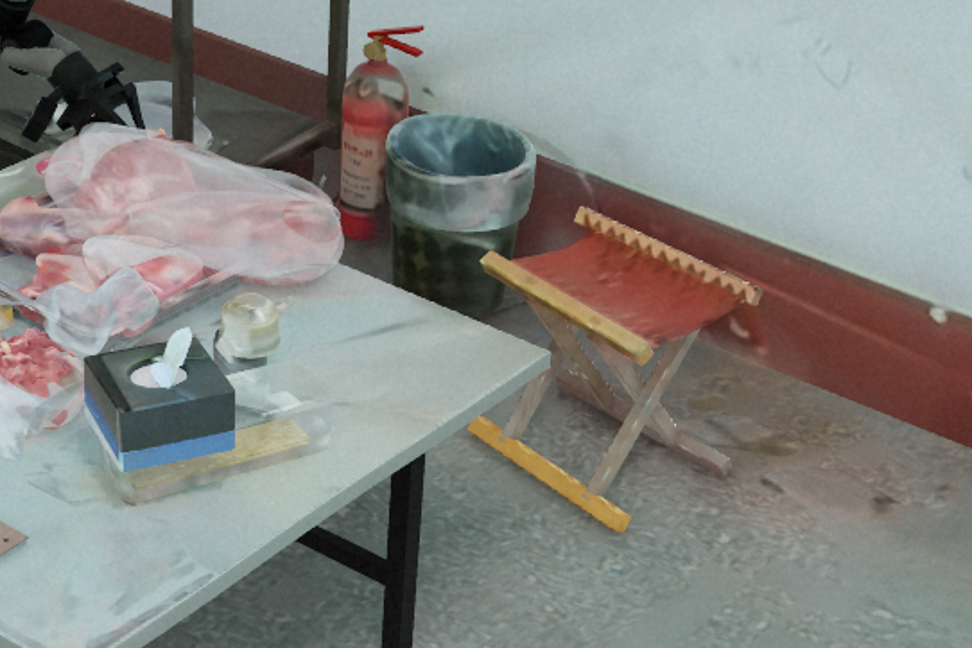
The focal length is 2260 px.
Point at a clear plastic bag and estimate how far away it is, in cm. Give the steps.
Pixel: (135, 219)
Opposite edges: (57, 205), (329, 198)
Span in the image = sqrt((329 - 57)^2 + (205 - 198)^2) = 272 px
Real span: about 34.1 cm
Depth = focal length * real span / span in the image = 2260 * 34.1 / 272 = 283.3 cm
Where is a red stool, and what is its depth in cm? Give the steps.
Pixel: (578, 284)
Opposite edges: (549, 486), (662, 242)
Span in the image = sqrt((662 - 549)^2 + (486 - 242)^2) = 269 px
Real span: about 37.5 cm
Depth = focal length * real span / span in the image = 2260 * 37.5 / 269 = 315.1 cm
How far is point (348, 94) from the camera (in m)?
3.65
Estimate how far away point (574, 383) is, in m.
3.39
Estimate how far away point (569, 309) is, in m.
3.02
